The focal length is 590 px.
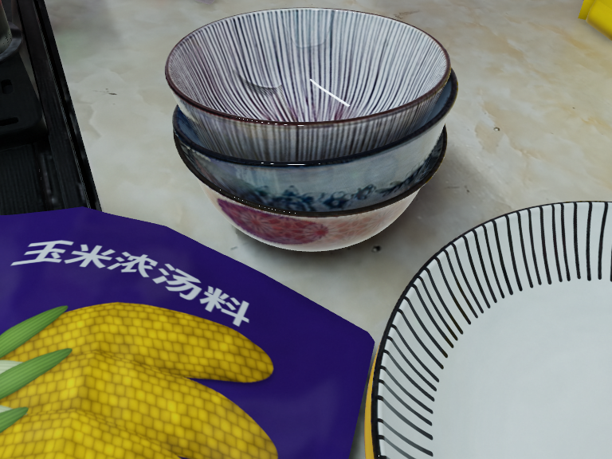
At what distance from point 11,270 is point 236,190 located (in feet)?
0.33

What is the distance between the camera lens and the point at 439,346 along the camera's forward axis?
213mm

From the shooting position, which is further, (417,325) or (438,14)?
(438,14)

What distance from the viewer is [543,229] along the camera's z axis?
0.780ft

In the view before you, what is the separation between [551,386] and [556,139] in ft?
0.59

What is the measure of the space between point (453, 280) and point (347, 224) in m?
0.04

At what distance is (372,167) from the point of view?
207mm

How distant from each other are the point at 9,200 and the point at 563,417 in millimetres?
269

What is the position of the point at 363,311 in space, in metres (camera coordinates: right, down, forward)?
(0.025, 0.036, 0.260)

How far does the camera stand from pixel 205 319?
23.7 centimetres

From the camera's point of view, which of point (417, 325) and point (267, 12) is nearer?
point (417, 325)

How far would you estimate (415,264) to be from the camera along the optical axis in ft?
0.92

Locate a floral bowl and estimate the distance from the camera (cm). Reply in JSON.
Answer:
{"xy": [269, 229], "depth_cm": 23.5}

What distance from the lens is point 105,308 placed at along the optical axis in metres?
0.23

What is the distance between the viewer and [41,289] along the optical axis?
23.0 centimetres

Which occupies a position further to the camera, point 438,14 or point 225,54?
point 438,14

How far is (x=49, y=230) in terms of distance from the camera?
265 mm

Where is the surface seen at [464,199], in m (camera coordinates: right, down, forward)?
(0.083, -0.016, 0.311)
